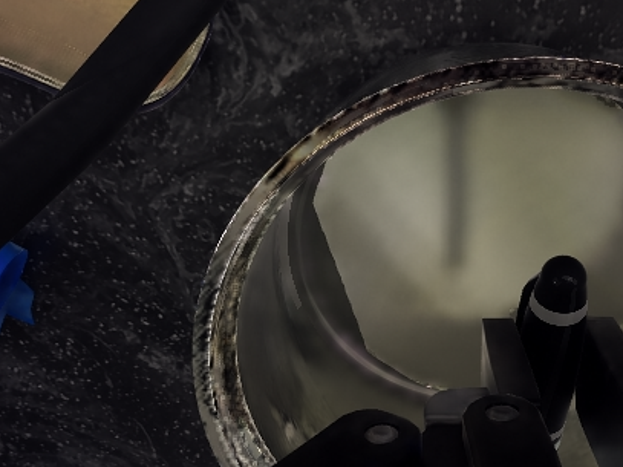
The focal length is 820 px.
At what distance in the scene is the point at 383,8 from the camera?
0.938 feet

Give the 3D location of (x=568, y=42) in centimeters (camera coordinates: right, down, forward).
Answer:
(9.1, -6.7, 28.4)

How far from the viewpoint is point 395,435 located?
0.390 feet

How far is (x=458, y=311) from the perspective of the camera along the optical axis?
32.5 cm

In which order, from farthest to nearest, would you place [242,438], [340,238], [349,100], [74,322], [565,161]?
[74,322]
[340,238]
[565,161]
[349,100]
[242,438]

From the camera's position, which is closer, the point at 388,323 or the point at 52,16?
the point at 52,16

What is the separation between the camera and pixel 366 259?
0.320 m

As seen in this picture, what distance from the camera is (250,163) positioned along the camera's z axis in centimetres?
31.3

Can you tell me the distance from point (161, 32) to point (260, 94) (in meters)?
0.245

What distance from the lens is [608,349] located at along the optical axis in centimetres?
14.6

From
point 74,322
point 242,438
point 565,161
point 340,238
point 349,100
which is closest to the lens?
point 242,438

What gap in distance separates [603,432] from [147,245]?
222mm

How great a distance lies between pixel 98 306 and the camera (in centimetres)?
34.4

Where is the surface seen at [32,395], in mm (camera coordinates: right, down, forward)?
(-121, 71, 365)

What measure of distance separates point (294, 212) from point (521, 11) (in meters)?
0.110

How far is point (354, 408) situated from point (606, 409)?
0.184 metres

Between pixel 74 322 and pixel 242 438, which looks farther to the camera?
pixel 74 322

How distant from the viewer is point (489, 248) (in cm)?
31.3

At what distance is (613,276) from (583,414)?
0.167m

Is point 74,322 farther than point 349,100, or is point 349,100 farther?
point 74,322

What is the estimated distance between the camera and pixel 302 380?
302mm

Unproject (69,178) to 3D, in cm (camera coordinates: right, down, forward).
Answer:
(-1.7, -0.4, 5.8)

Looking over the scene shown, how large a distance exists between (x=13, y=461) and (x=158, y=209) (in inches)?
5.77
